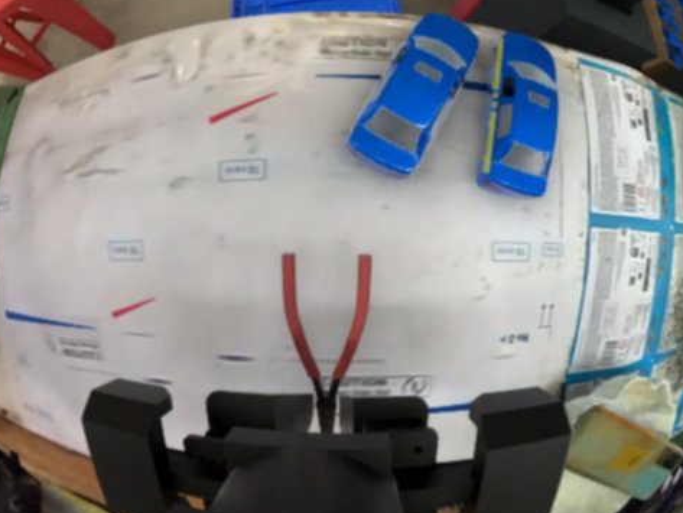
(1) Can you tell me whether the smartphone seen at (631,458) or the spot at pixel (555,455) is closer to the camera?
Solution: spot at pixel (555,455)
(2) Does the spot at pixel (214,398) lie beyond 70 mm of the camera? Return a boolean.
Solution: True
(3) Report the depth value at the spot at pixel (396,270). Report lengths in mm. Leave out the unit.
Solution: 224
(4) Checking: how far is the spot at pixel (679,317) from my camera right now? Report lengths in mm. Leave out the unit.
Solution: 222
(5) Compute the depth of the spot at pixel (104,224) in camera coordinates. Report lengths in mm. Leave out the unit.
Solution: 221
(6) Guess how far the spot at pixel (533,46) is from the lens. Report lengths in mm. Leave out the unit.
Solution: 177
